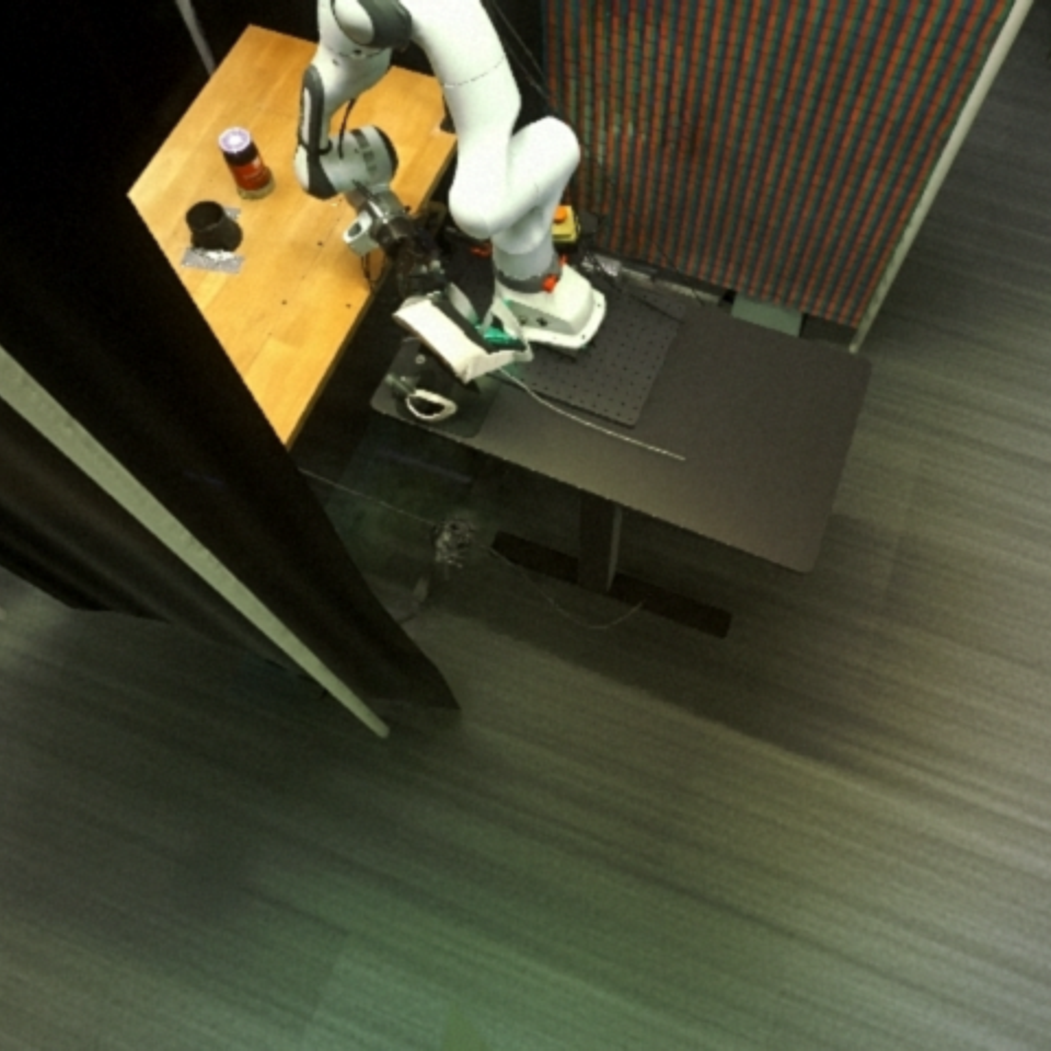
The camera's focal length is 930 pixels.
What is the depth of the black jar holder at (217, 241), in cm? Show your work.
Physical span ≈ 13.8 cm
Edge pixels: (211, 271), (219, 204)
Span in the image = √((219 − 211)² + (271 − 204)²) = 67 px
Depth = focal length × physical span / span in the image = 930 × 13.8 / 67 = 191.6 cm
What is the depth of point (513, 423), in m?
1.799
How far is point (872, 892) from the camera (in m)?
2.268
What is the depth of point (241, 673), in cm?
245.7
